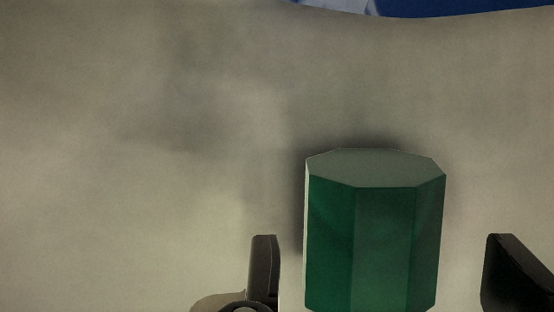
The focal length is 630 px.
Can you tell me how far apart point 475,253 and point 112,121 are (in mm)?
122

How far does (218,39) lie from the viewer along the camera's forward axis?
7.21 inches

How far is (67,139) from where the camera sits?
0.19 meters

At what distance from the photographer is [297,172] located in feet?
0.64

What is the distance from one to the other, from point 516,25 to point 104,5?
0.12 meters

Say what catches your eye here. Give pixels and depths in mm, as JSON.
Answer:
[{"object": "green block", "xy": [380, 235], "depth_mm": 161}]

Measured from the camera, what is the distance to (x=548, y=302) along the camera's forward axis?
5.10 inches

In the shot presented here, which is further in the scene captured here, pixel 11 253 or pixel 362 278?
pixel 11 253

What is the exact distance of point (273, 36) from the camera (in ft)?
0.60

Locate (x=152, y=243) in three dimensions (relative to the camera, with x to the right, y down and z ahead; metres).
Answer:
(-0.039, 0.028, 0.200)

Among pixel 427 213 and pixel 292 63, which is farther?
pixel 292 63

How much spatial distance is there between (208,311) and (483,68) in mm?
112

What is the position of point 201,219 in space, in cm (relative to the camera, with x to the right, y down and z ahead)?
(-2.4, 2.0, 19.8)

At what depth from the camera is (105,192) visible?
0.640 ft

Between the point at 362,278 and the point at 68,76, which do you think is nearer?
the point at 362,278

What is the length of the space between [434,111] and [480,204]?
0.113 ft

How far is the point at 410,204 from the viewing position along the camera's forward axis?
15.9 centimetres

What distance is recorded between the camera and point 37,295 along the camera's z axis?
0.669 feet
